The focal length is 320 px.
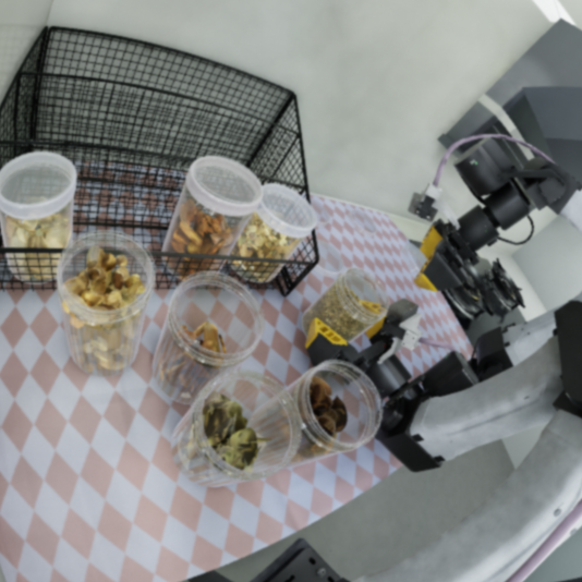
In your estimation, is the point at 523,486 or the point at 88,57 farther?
the point at 88,57

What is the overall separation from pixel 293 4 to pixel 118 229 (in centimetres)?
42.0

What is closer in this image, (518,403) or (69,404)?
(518,403)

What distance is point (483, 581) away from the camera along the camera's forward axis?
0.320 ft

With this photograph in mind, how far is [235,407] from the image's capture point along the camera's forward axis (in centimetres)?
28.0

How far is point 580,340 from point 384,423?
22.7 centimetres

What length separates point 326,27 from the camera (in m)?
0.386

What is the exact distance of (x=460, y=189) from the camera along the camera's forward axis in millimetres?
936

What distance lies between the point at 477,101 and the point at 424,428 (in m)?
0.751

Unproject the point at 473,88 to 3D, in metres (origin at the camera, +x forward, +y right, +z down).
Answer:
(0.561, 0.422, -0.493)

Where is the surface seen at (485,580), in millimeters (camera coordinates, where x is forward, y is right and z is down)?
(97, 102, 161)

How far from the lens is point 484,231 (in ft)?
1.248

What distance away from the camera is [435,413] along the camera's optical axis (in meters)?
0.282

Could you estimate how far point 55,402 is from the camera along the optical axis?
0.797ft

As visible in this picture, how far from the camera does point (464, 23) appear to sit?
399 millimetres

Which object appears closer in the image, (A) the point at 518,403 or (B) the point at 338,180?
(A) the point at 518,403

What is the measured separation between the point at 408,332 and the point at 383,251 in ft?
1.473
